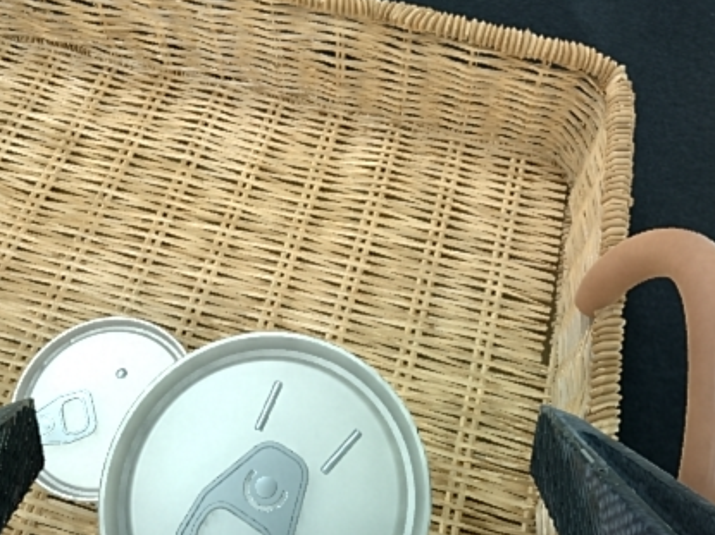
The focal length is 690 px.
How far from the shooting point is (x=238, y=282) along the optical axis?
0.925 ft

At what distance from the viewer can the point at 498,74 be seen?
0.285 meters

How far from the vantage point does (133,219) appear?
293 millimetres

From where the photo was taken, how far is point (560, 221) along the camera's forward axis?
306mm

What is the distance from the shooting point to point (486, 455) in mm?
256

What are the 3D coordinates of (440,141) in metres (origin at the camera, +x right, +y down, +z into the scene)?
(0.038, -0.058, 0.320)

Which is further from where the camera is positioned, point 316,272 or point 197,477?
point 316,272

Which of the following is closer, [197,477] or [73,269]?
[197,477]

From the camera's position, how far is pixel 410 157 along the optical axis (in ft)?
1.027

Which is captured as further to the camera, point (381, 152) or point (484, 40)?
point (381, 152)

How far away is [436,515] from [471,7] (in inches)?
10.17

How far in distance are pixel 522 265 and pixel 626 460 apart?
0.193m

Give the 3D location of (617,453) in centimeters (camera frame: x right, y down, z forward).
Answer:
(3.9, 2.8, 10.5)

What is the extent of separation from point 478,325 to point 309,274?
0.234 ft

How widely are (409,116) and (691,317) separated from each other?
20.7 cm

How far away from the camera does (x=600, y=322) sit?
0.217 meters

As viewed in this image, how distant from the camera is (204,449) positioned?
0.376 ft

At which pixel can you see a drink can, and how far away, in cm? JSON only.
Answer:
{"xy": [217, 492], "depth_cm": 11.1}
